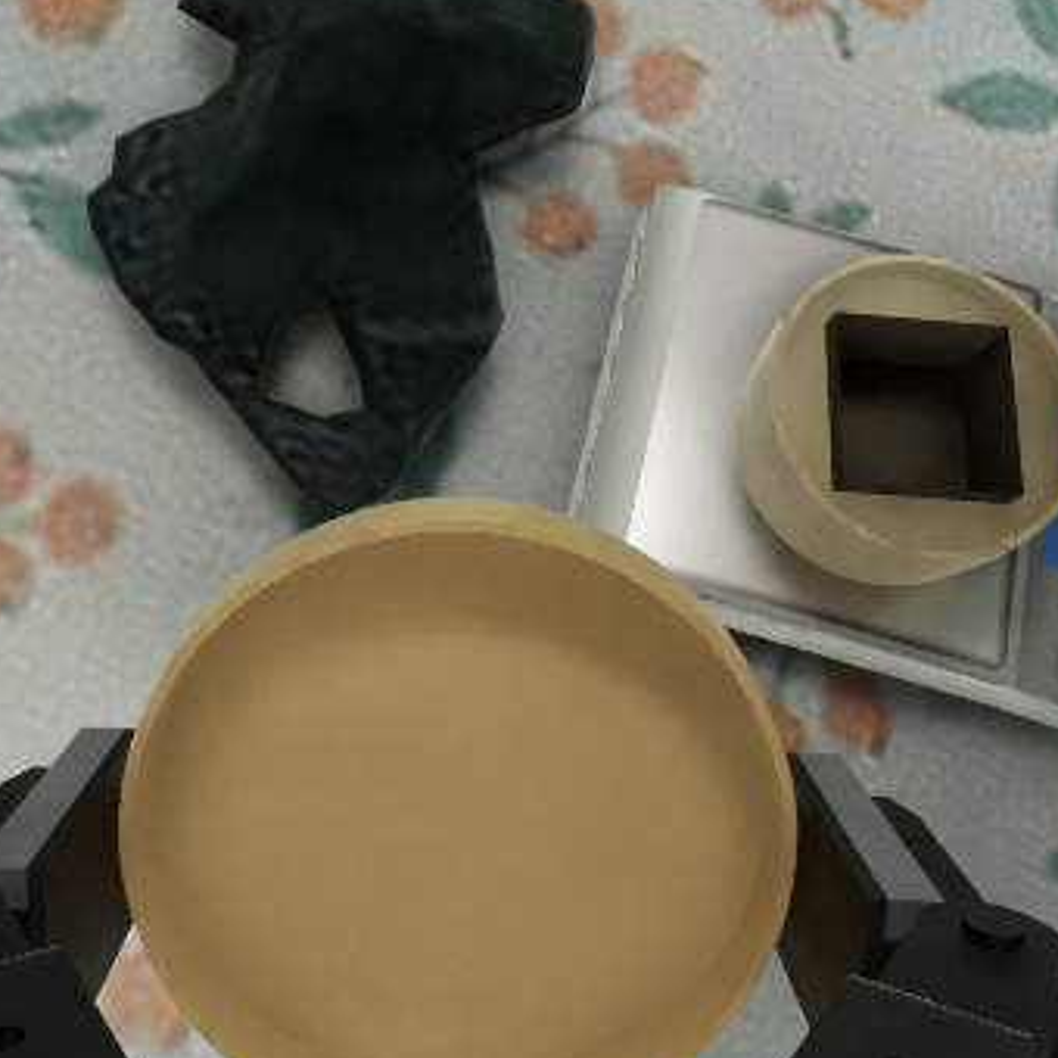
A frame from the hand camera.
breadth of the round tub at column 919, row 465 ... 0.072 meters
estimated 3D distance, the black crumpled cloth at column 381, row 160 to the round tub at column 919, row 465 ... 0.145 meters
